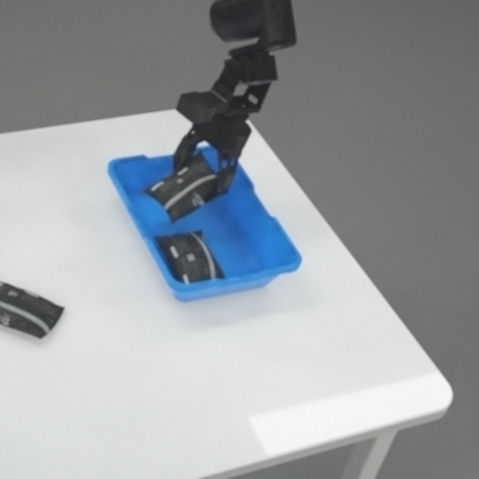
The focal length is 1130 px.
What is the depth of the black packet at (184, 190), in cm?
200.9
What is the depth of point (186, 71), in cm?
363.2
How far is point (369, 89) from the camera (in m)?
3.705
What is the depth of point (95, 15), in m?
3.795
